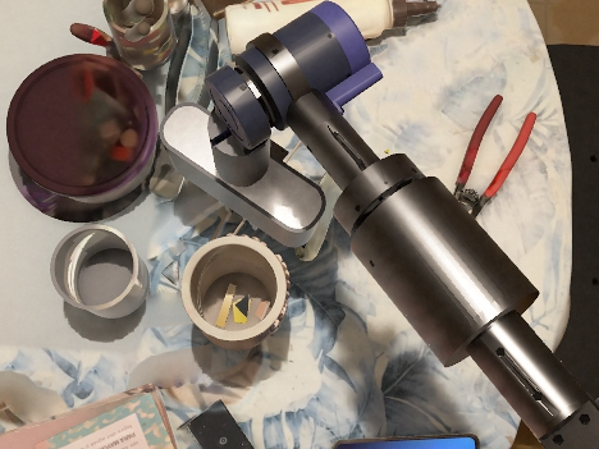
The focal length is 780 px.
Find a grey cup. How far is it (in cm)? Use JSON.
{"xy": [77, 270], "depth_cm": 82.2}
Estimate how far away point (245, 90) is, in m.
0.512
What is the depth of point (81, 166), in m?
0.779
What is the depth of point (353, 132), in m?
0.512
